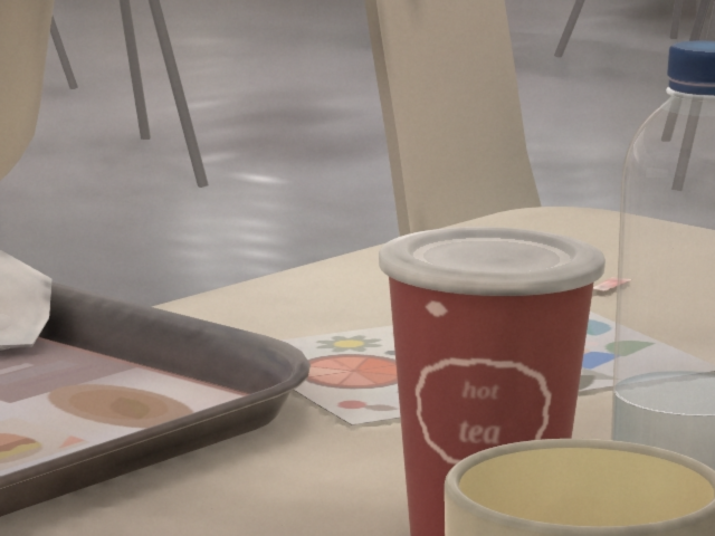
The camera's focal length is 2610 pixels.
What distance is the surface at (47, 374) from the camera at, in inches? 50.9 inches, roughly.
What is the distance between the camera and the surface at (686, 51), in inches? That's 41.1 inches.
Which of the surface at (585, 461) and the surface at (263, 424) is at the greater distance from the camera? It's the surface at (263, 424).
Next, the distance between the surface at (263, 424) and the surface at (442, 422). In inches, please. The distance is about 7.6 inches.
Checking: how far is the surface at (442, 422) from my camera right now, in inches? Approximately 41.4 inches.
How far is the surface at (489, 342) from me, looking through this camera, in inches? 40.6 inches.
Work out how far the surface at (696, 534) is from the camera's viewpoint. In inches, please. The surface at (696, 534) sits about 32.3 inches away.
